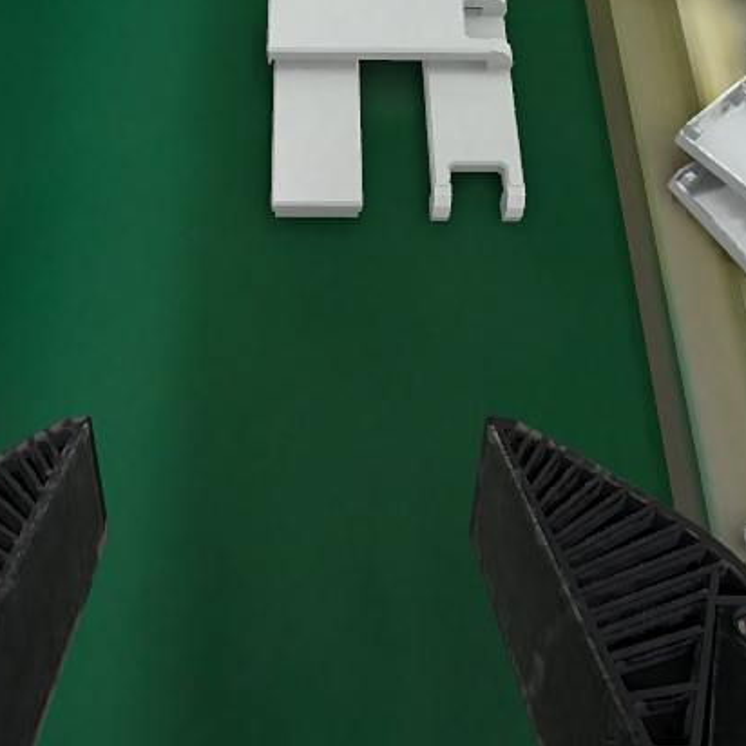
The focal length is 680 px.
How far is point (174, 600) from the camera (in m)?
0.239
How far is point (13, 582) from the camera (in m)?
0.084
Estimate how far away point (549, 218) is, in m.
0.288
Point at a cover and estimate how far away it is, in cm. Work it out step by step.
Pixel: (305, 26)
Edge pixels: (268, 21), (465, 26)
Span in pixels = √((465 - 268)² + (26 - 21)²) = 197 px
Actual span ≈ 8.5 cm
Depth = focal length · actual span / span in pixels = 680 · 8.5 / 197 = 29.3 cm
